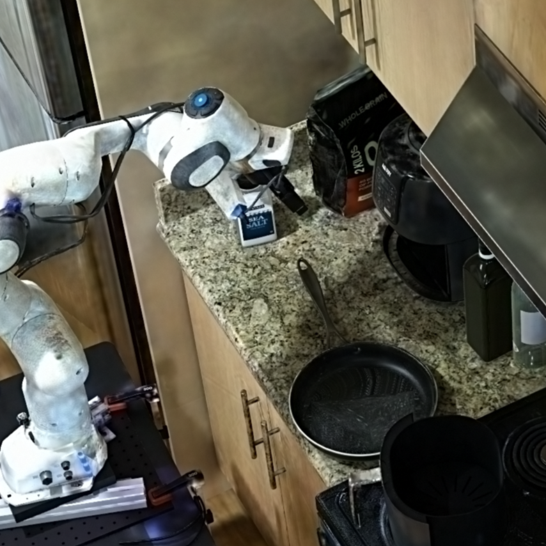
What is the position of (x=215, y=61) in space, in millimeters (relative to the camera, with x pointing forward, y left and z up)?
(4385, 112, 408)

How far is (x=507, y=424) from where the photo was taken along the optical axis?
4082 mm

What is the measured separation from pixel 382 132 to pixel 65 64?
607 millimetres

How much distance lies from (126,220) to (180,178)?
69.3cm

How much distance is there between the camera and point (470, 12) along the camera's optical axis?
11.252 feet

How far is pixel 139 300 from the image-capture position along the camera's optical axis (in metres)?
4.75

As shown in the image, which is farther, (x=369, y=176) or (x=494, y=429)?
(x=369, y=176)

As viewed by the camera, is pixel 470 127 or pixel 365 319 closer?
pixel 470 127

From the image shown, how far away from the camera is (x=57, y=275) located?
16.520 ft

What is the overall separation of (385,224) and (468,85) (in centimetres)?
107.7

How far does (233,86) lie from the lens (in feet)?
14.60

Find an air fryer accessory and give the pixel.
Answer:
(453, 506)

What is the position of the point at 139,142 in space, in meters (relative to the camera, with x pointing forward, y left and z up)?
(3.946, 0.232, 0.227)

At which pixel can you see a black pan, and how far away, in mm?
[329, 415], 4199 mm

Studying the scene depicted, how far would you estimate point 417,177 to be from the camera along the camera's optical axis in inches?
163.89

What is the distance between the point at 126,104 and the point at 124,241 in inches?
15.12

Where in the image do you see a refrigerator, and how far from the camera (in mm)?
(36,29), 4182 mm

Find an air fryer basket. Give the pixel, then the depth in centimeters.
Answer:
[413,538], 379.7 centimeters

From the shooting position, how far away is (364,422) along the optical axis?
417.9 centimetres

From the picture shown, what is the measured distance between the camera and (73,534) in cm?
420.1
